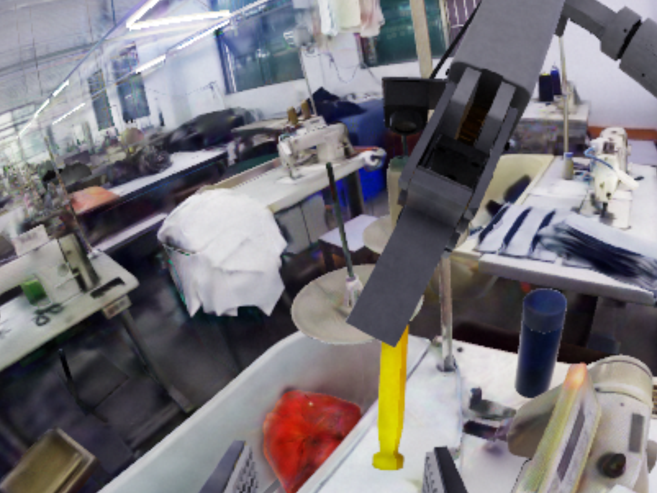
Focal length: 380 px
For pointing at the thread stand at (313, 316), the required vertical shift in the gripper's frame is down.
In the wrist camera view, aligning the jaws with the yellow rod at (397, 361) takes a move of 23 mm to the right and 27 mm up.
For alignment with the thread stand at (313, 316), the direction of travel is left.
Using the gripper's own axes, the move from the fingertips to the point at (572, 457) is 180 mm to the right, 121 mm down and 111 mm forward.
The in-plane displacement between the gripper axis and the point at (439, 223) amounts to 41 mm to the right and 85 mm up.
